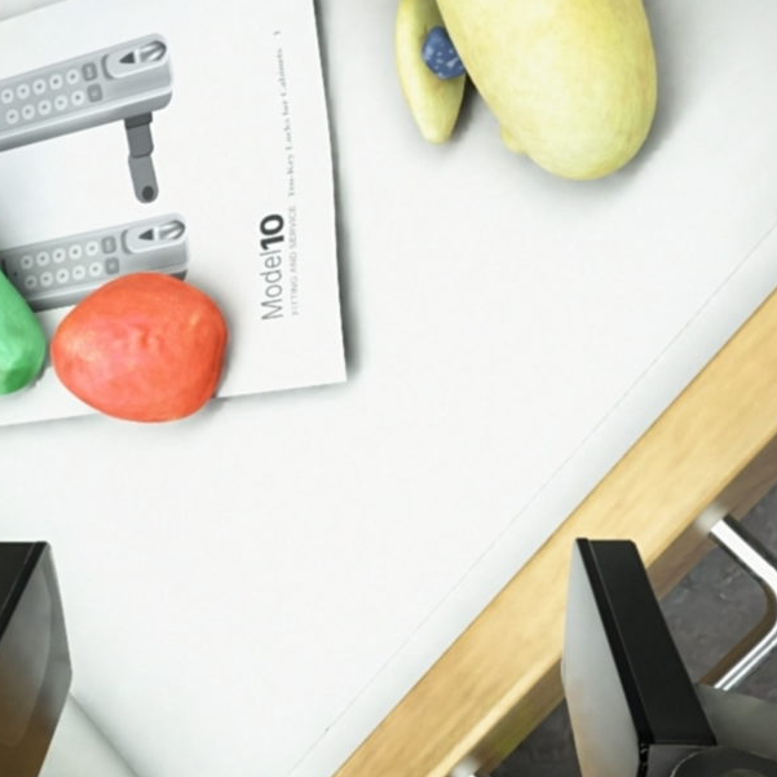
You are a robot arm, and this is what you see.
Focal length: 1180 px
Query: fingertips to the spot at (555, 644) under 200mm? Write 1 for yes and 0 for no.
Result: 1
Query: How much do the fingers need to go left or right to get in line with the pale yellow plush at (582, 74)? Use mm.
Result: right by 60mm
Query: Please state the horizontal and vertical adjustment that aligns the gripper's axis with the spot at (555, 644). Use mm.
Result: right by 44mm, down by 63mm
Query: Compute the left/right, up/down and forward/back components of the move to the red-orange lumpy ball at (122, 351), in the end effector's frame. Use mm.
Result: left by 74mm, down by 63mm, forward by 225mm
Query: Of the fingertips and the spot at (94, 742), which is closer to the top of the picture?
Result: the fingertips
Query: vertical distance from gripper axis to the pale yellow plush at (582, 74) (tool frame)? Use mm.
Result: up by 28mm
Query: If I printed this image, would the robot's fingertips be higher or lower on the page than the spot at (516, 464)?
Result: lower
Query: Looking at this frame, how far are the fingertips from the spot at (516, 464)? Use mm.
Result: 231mm
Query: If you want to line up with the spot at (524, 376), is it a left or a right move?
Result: right
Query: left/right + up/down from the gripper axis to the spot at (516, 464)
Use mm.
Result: right by 51mm, down by 93mm
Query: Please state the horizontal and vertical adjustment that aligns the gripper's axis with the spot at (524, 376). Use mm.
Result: right by 53mm, down by 67mm
